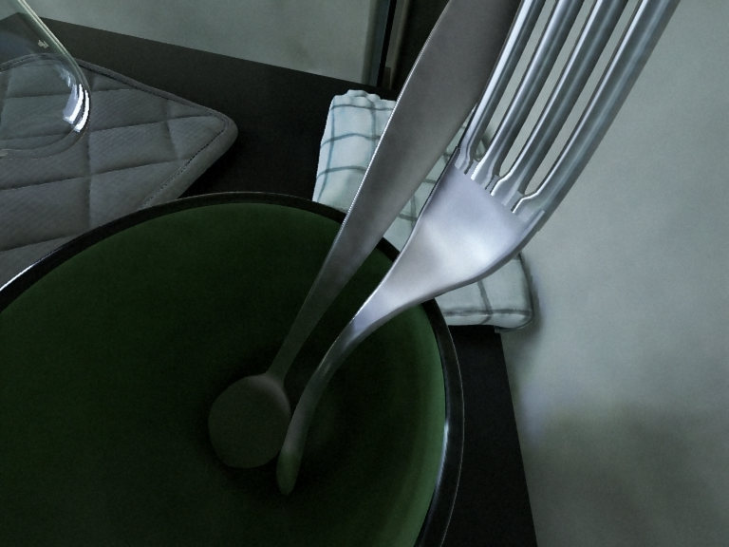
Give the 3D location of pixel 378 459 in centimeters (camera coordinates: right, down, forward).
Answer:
(0.5, 7.4, 10.8)

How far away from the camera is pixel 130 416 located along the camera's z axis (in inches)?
3.71

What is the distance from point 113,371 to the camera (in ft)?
0.278

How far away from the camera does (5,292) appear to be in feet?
0.157

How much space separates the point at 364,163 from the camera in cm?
21.4

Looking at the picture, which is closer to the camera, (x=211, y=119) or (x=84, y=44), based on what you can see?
(x=211, y=119)

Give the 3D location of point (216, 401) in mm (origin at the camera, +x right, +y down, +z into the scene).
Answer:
(-61, 53, 112)

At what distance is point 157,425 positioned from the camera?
10.5 cm

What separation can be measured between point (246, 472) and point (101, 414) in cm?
6.5

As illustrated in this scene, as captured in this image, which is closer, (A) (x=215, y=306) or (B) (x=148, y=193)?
(A) (x=215, y=306)

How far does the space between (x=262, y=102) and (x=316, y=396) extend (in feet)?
0.994

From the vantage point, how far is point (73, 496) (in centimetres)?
6.7

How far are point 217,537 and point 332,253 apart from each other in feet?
0.358

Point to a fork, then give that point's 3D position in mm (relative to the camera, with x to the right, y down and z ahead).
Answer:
(476,235), at (21, -7, 51)

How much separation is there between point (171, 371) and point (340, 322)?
0.073 meters

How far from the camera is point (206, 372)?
0.127 meters

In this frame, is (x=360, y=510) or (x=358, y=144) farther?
(x=358, y=144)

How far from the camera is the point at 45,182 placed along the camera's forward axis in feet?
0.585
